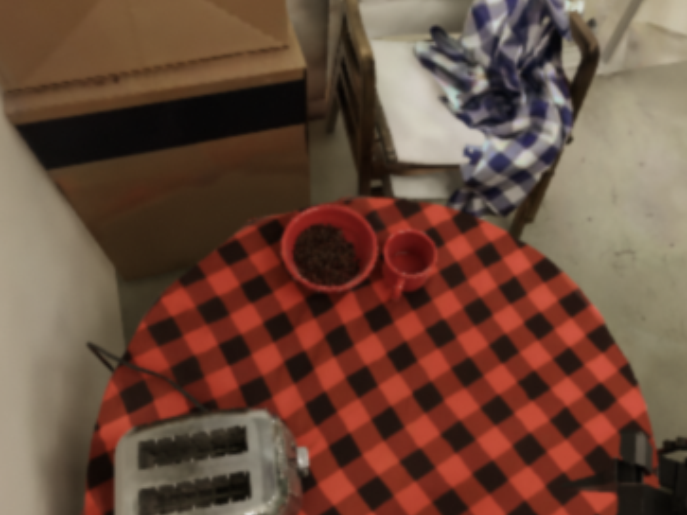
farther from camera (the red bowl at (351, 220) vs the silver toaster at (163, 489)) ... red bowl
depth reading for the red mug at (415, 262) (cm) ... 121.6
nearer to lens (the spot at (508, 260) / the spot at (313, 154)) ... spot at (508, 260)
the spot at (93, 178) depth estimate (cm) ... 154.1
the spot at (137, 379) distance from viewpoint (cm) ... 111.9
